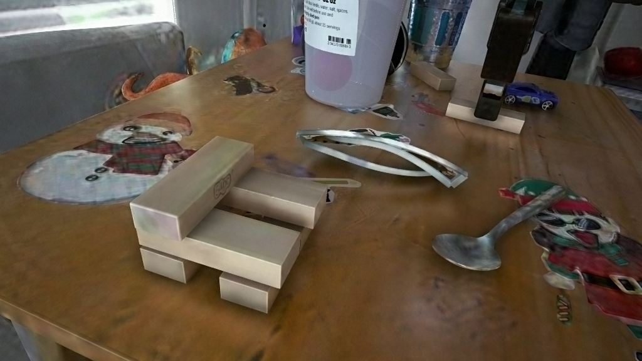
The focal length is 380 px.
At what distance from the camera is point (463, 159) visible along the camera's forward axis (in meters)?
0.330

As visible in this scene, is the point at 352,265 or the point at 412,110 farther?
the point at 412,110

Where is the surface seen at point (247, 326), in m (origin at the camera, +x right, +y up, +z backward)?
(-0.033, -0.066, -0.173)

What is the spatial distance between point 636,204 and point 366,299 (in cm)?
24.3

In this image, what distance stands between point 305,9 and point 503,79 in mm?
198

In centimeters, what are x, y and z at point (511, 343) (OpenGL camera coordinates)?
(8.8, -7.6, -17.8)

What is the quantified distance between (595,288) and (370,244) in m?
0.126

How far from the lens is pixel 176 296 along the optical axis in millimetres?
183

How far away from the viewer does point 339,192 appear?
0.271 metres

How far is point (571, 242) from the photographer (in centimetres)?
24.5

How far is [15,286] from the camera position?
18.0 cm

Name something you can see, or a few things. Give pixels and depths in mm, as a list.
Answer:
- white sunglasses (430,163): 293 mm
- single wooden block (447,83): 480 mm

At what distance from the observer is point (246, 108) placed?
0.380m

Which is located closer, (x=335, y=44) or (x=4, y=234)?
(x=4, y=234)

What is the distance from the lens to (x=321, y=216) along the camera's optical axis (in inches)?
9.65

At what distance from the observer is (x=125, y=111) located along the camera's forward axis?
35.0 centimetres

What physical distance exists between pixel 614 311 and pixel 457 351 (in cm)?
9.6

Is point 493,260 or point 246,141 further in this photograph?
point 246,141
